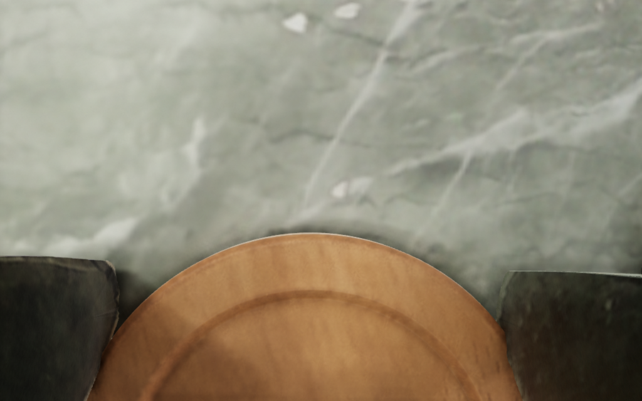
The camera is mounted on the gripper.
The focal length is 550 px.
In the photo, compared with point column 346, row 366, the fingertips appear higher.
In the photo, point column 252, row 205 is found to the left of the gripper.
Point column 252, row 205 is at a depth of 11 centimeters.
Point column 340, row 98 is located 3 centimeters from the end effector's fingertips.
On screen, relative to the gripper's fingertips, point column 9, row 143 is higher.
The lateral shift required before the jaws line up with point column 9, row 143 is 6 centimeters left.
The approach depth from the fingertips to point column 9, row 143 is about 2 centimeters.
